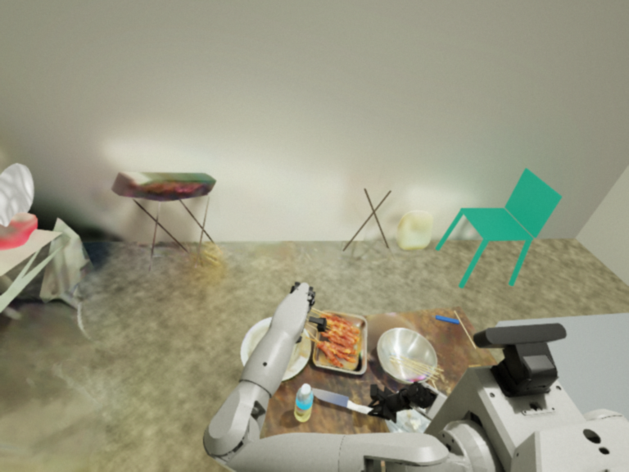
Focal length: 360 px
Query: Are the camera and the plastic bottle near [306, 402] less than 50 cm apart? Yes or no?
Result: no
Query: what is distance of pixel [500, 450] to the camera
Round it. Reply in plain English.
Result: Along the camera's viewing axis, pixel [500, 450] is 63 cm out.
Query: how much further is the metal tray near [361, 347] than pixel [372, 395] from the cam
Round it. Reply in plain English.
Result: Along the viewing axis, the metal tray near [361, 347] lies beyond pixel [372, 395] by 32 cm.
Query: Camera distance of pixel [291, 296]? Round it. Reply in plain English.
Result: From where the picture was taken, pixel [291, 296] is about 106 cm away.
